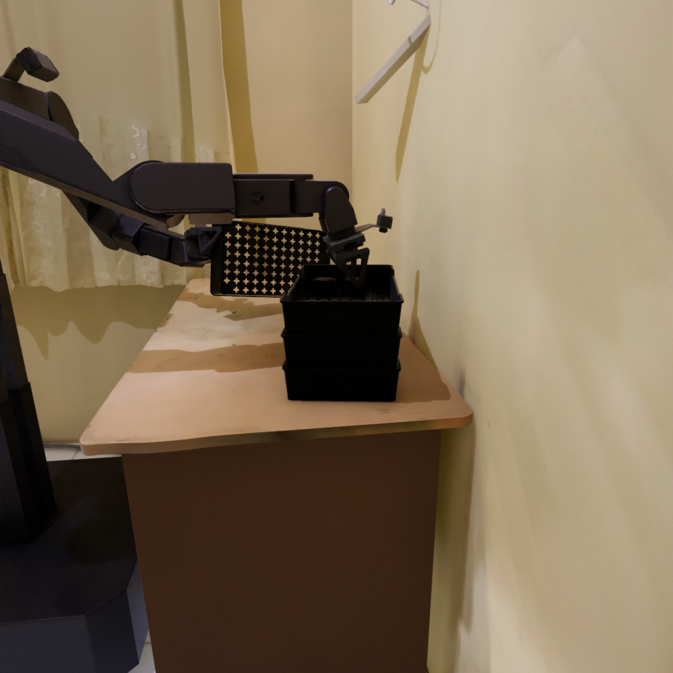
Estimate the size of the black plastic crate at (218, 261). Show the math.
True size ≈ 32.6 cm
Edge pixels: (210, 257), (330, 262)
Apparent size = √((330 - 210)² + (262 - 257)²) = 120 px
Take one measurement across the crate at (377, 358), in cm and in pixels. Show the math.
True size ≈ 18.3 cm
Edge pixels: (283, 348), (399, 348)
Apparent size = 399 - 283 = 116 px
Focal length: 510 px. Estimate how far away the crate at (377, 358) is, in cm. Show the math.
Depth = focal length · true size / apparent size = 510 · 18.3 / 116 = 80.5 cm
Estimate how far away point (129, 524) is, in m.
1.254
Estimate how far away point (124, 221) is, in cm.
143.1
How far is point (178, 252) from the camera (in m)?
1.341
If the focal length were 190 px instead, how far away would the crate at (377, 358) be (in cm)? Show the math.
Depth = focal length · true size / apparent size = 190 · 18.3 / 116 = 30.0 cm
